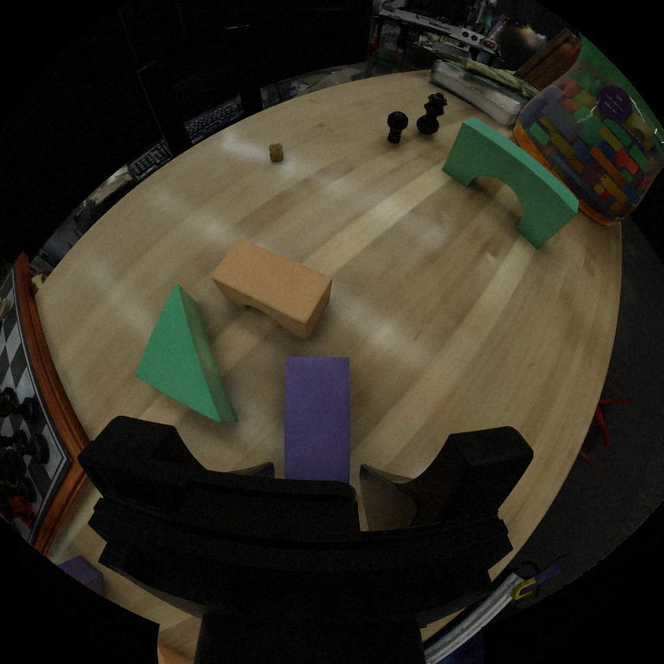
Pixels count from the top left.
the arch block at <286, 294> camera range	16.7 cm
the green arch block at <538, 218> offset from the gripper tips along pointing direction	13.1 cm
the arch block at <286, 294> left/right of gripper	Left
sideways alignment to the green arch block at <538, 218>	23.7 cm right
vertical end effector jog to the green arch block at <538, 218> in wrist frame	17.0 cm up
lens-to-green triangle block at <190, 379> distance	14.9 cm
the point at <566, 336> relative offset (hand frame)	26.4 cm right, 5.0 cm up and 8.1 cm forward
